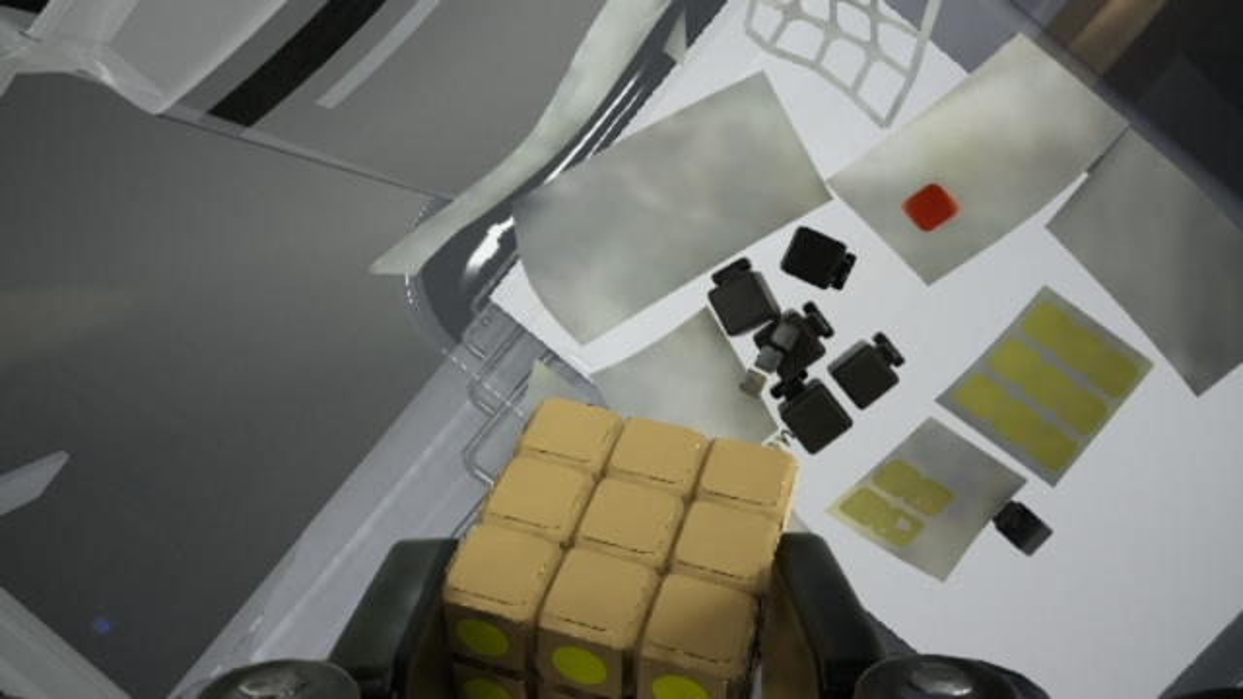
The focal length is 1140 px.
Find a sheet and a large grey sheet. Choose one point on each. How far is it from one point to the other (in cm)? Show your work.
Sheet: pixel (940, 193), depth: about 43.5 cm
Large grey sheet: pixel (643, 212), depth: about 44.8 cm
Gap in the image plane: about 11.4 cm
Depth gap = 44.8 - 43.5 = 1.3 cm
Straight-line distance = sqrt(gap in the image plane^2 + depth gap^2) = sqrt(11.4^2 + 1.3^2) = 11.5 cm
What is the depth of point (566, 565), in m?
0.11
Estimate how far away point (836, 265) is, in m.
0.43
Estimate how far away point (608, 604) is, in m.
0.11
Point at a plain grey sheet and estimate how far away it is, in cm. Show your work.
Location: (1113, 233)
Edge pixels: (1120, 304), (1223, 212)
Span in pixels = sqrt((1223 - 1120)^2 + (304 - 212)^2) = 138 px
Real span: about 5.1 cm
Distance = focal length * real span / span in pixels = 1140 * 5.1 / 138 = 42.1 cm
